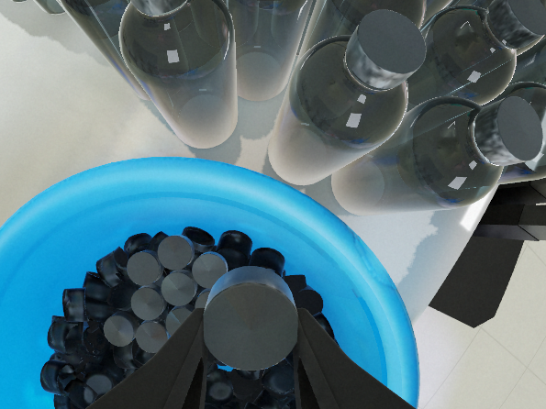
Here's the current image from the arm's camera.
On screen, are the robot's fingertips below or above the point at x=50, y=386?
above
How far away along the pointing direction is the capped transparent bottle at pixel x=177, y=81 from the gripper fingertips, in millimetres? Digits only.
106
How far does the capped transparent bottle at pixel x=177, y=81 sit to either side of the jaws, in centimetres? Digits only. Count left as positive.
3.6
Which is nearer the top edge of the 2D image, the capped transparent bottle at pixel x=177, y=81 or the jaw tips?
the capped transparent bottle at pixel x=177, y=81
